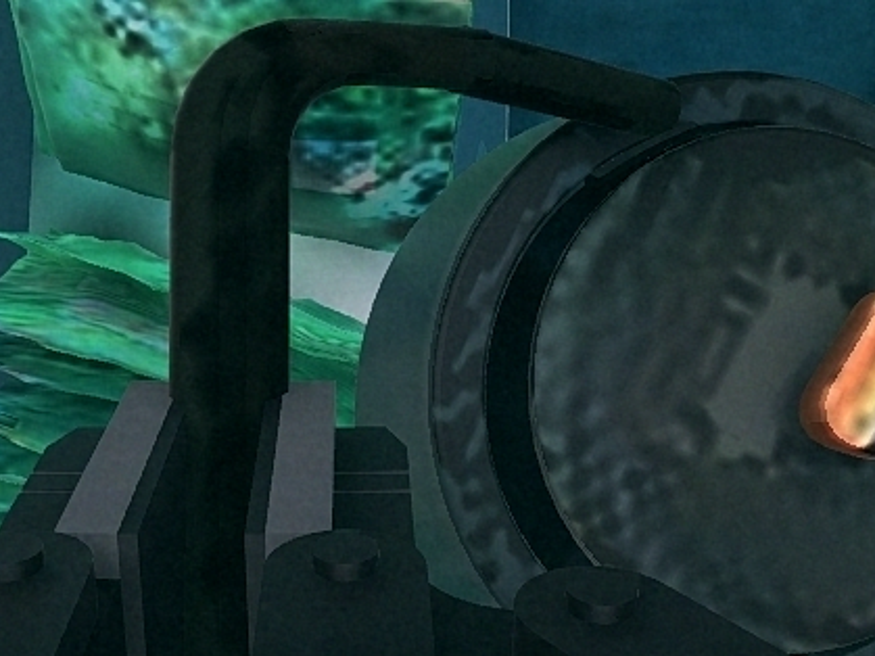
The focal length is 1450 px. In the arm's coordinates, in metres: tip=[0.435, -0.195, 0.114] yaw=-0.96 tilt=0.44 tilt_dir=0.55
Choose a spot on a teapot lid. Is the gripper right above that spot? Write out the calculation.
Teapot lid: pixel (846, 400)
Going straight down, the gripper lands at: (292, 495)
Gap right in the picture ≈ 0.068 m
Gap up in the picture ≈ 0.011 m
Picture right, in the arm's axes = (cos(yaw), sin(yaw)) = (cos(-0.96), sin(-0.96)) = (0.574, -0.819)
Picture up, in the arm's axes = (-sin(yaw), cos(yaw)) = (0.819, 0.574)
Move = gap right × picture right + gap up × picture up = 0.068 × (0.574, -0.819) + 0.011 × (0.819, 0.574) = (0.048, -0.049) m
Target = tip + move = (0.435, -0.195) + (0.048, -0.049) = (0.483, -0.244) m
Distance to move = √(0.048² + (-0.049)²) = 0.069 m
Lined up (within 0.02 m)? 0.069 ≥ 0.02, so no
